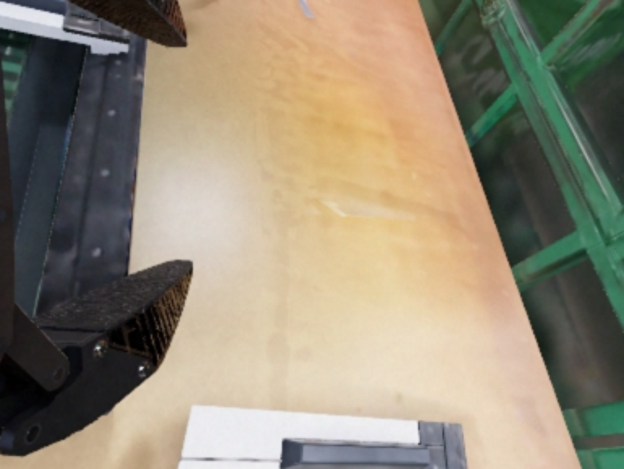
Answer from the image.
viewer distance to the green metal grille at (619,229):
35.0 cm
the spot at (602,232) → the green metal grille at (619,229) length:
1.8 cm
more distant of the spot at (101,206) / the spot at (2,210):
The spot at (101,206)
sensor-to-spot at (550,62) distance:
44.9 cm
